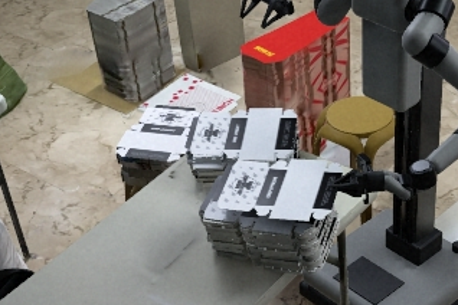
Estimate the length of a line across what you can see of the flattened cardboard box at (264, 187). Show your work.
Physical size ≈ 32.6 cm
Edge pixels: (217, 186), (336, 191)
Size in the image = sqrt((336 - 217)^2 + (191 - 186)^2) = 119 px
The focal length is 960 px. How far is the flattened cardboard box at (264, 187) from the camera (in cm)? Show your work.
Distance from the camera = focal length * physical size / size in the image = 960 * 32.6 / 119 = 263.0 cm
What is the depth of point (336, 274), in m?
3.356
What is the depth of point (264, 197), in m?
2.556
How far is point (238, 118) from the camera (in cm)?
299.7
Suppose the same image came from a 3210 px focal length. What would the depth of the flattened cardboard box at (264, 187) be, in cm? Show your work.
Distance from the camera = focal length * physical size / size in the image = 3210 * 32.6 / 119 = 879.4 cm
